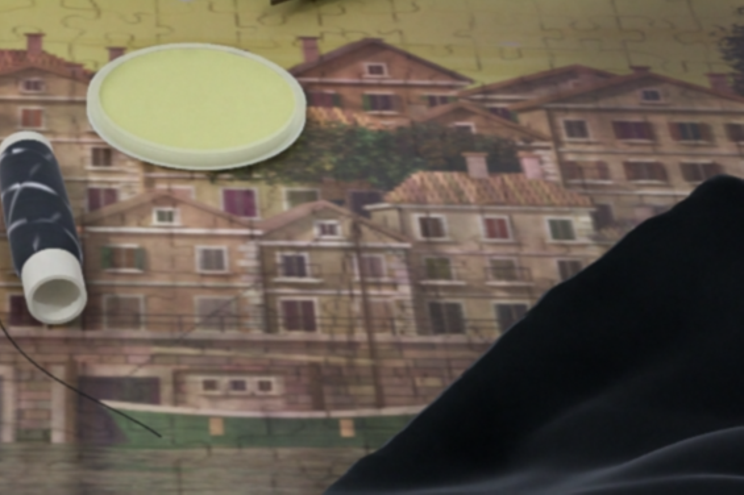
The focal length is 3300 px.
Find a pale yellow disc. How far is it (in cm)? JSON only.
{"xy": [236, 113], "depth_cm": 70.5}
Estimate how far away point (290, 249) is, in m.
0.67
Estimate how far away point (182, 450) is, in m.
0.61
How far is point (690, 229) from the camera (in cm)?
65.0
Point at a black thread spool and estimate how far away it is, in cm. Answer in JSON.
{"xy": [33, 203], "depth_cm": 65.3}
